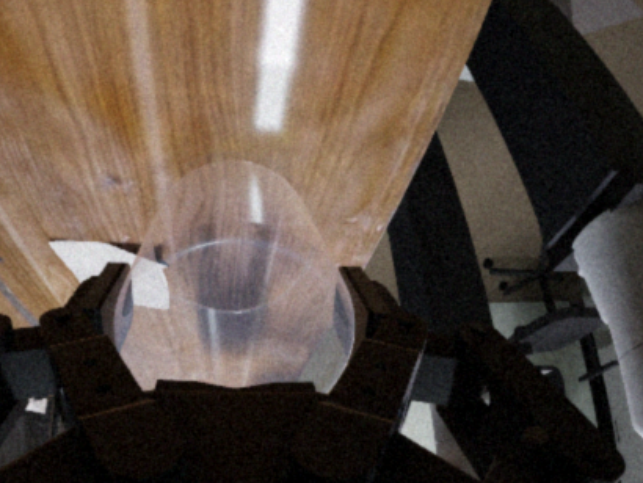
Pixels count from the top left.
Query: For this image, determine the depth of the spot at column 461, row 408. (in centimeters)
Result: 11.0
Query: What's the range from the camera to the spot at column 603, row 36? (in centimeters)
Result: 122.5
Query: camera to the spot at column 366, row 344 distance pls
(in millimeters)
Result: 91
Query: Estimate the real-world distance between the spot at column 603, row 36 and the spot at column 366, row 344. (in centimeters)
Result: 162.6
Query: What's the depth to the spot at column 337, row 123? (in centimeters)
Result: 33.6
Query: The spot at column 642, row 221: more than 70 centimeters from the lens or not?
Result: No.
